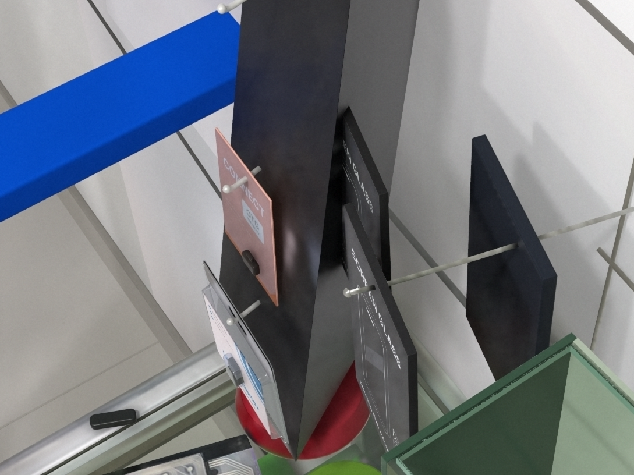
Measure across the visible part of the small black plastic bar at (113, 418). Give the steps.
Real size ≈ 3.5 cm
Edge pixels: (89, 422), (136, 415)
Size in pixels = √((136 − 89)² + (422 − 415)²) = 48 px
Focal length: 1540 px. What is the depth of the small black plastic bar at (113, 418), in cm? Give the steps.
Distance = focal length × real size ÷ size in pixels = 1540 × 3.5 ÷ 48 = 112.3 cm
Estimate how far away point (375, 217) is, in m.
0.81
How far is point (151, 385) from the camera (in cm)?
117.9
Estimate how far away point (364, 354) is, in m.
0.87
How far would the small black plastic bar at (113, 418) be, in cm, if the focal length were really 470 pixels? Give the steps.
Distance = focal length × real size ÷ size in pixels = 470 × 3.5 ÷ 48 = 34.3 cm
